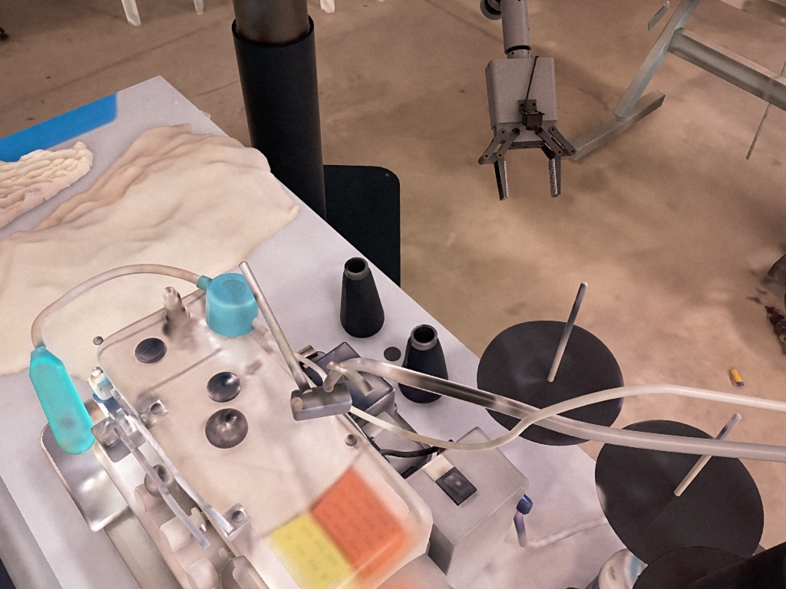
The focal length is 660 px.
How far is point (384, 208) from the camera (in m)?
1.76
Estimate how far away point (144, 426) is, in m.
0.48
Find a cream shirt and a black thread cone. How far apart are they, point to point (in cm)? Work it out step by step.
Cream shirt: at (57, 169), depth ≈ 99.2 cm
Black thread cone: at (357, 311), depth ≈ 80.0 cm
Gap across the image ≈ 50.3 cm
Depth gap = 99.2 − 80.0 = 19.2 cm
Total distance = √(gap across the image² + depth gap²) = √(50.3² + 19.2²) = 53.8 cm
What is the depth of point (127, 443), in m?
0.46
